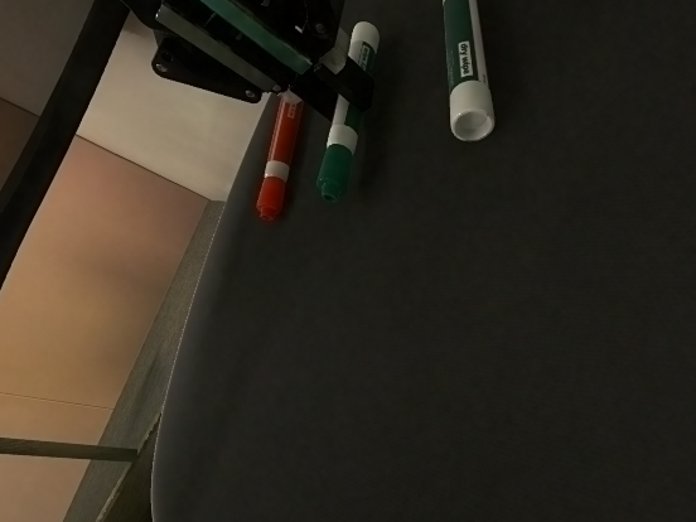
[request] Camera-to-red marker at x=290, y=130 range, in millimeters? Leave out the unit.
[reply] 324
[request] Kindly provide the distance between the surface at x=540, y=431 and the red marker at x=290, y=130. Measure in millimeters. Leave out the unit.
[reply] 270
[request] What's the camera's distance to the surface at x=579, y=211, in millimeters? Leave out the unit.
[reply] 137
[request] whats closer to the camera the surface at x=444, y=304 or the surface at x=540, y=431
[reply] surface at x=540, y=431
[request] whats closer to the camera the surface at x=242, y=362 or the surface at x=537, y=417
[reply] surface at x=537, y=417
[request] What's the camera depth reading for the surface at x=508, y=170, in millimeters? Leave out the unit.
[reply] 165
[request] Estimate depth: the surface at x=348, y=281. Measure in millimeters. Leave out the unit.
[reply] 215
